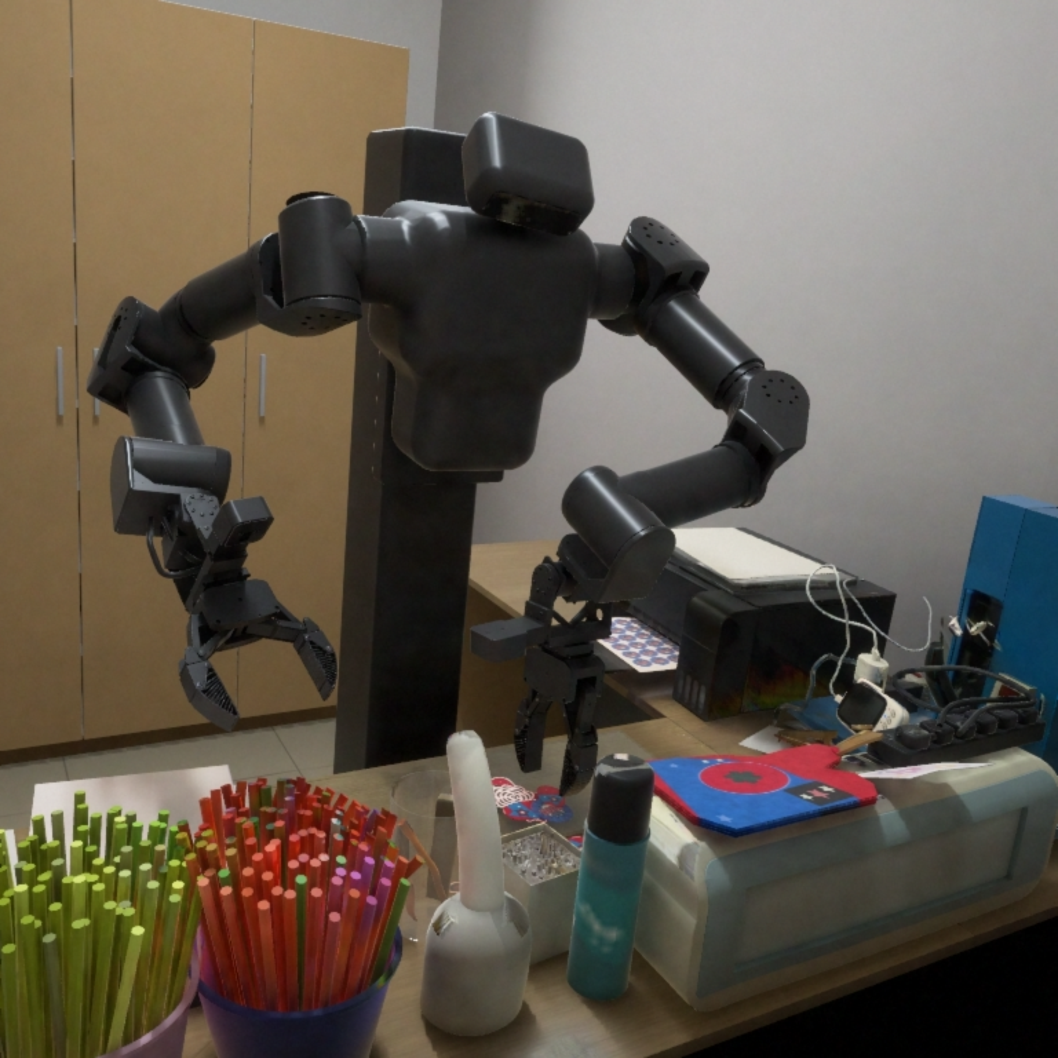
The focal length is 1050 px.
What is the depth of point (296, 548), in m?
2.889
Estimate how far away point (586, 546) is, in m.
1.175
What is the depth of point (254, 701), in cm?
295.3
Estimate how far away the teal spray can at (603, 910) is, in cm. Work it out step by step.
True size ~ 5.7 cm
Endpoints: (574, 907), (637, 915)
Size in the image = sqrt((637 - 574)**2 + (915 - 907)**2) = 64 px
Distance from the camera = focal length * true size / size in the image = 1050 * 5.7 / 64 = 93.5 cm
